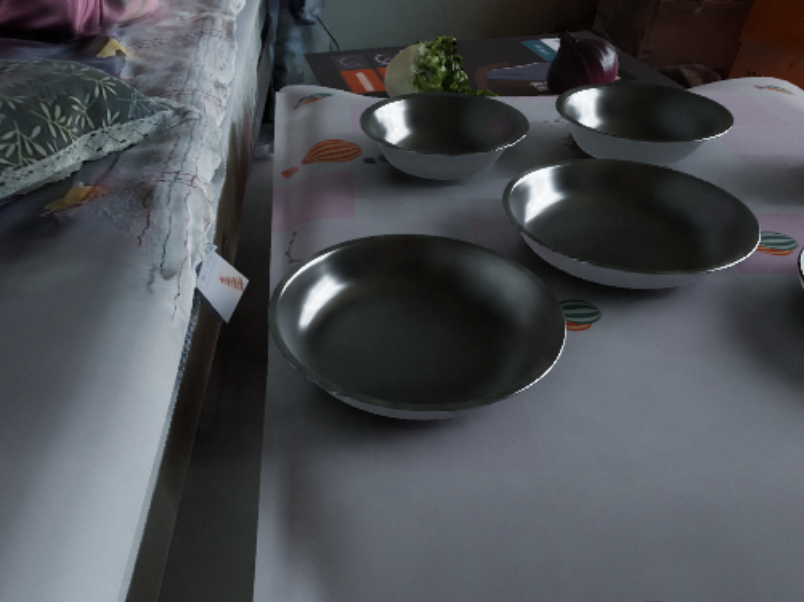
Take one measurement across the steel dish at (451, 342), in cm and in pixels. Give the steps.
Actual size ~ 18.3 cm
Edges: (270, 326), (566, 326)
Apparent size = 566 - 270 = 296 px
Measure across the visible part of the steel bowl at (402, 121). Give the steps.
Actual size ~ 14.6 cm
Edges: (367, 135), (526, 135)
Apparent size = 526 - 367 = 159 px
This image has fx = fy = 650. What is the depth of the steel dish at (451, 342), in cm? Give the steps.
Distance from the camera = focal length * actual size / apparent size = 650 * 18.3 / 296 = 40.2 cm
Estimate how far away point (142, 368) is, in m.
0.345
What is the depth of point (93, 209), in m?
0.458
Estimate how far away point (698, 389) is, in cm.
40.0
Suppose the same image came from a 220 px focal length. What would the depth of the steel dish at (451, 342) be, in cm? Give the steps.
Distance from the camera = focal length * actual size / apparent size = 220 * 18.3 / 296 = 13.6 cm
